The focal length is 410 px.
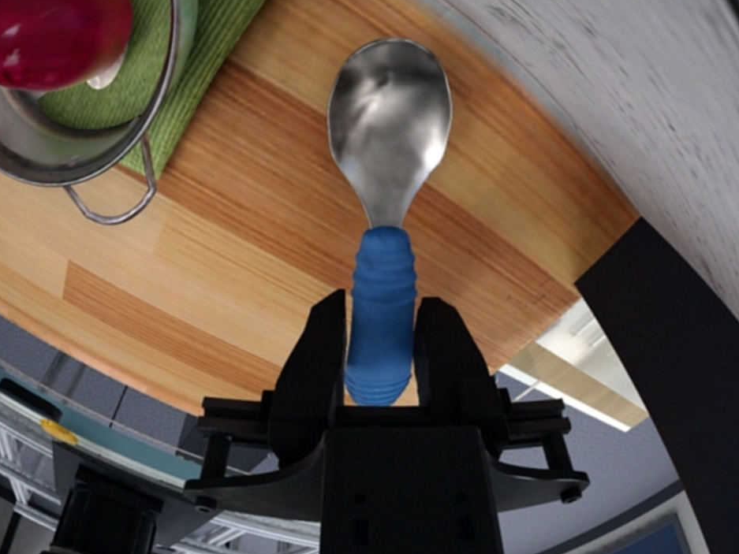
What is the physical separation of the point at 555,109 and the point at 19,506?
919 mm

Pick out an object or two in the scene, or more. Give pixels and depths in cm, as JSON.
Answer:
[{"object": "spoon", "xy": [390, 109], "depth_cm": 9.7}]

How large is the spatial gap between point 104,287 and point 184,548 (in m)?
0.482

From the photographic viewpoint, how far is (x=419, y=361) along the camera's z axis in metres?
0.121

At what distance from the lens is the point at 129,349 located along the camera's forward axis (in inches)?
7.85

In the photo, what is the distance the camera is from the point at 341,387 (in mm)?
107

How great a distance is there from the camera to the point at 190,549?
45.2 cm

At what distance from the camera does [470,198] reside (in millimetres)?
154

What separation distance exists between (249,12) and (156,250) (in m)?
0.106

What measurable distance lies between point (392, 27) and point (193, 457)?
87.7cm

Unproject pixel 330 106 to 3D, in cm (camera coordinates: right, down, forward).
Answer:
(-0.9, -4.1, 9.2)

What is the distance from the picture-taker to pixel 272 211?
15.4cm

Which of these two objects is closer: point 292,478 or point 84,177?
point 292,478

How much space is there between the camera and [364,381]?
0.137m

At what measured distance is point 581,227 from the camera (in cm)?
16.4

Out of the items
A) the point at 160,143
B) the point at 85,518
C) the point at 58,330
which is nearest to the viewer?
the point at 160,143

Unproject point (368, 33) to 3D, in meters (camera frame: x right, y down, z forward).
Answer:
(0.000, -0.078, 0.116)

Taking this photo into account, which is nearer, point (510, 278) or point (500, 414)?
point (500, 414)
